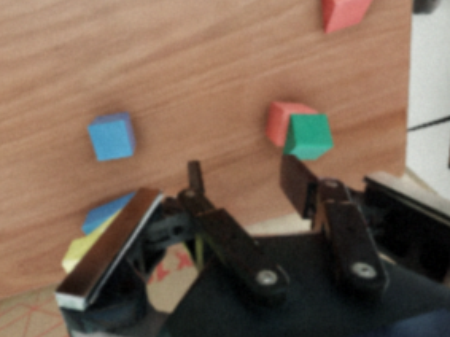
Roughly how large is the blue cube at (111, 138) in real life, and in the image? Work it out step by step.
Actual span ≈ 3.6 cm
Opposite edges: (108, 114), (115, 158)
Apparent span = sqrt((115 - 108)^2 + (158 - 114)^2) = 45 px
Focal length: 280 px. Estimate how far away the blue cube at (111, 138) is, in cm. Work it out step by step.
Depth = focal length * actual span / apparent span = 280 * 3.6 / 45 = 22.4 cm
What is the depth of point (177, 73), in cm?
23.1
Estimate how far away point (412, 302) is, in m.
0.07
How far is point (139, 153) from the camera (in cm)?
25.9
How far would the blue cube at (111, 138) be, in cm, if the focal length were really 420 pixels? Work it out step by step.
Depth = focal length * actual span / apparent span = 420 * 3.6 / 45 = 33.6 cm
